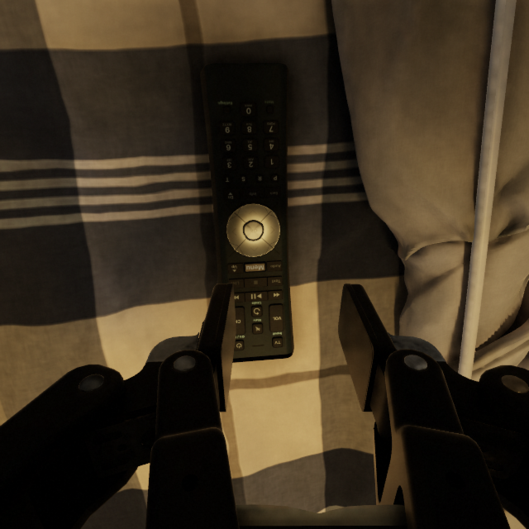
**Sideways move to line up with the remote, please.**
2.3 centimeters to the left

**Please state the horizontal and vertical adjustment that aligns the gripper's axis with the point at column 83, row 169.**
11.9 centimeters to the left and 2.8 centimeters up

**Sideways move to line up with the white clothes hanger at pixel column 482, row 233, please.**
10.4 centimeters to the right

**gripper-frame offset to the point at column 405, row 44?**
5.5 centimeters to the right, 8.9 centimeters up and 7.7 centimeters forward

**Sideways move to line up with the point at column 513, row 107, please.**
11.0 centimeters to the right

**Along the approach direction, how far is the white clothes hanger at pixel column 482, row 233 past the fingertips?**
6.1 centimeters

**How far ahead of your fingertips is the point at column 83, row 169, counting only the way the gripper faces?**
10.9 centimeters

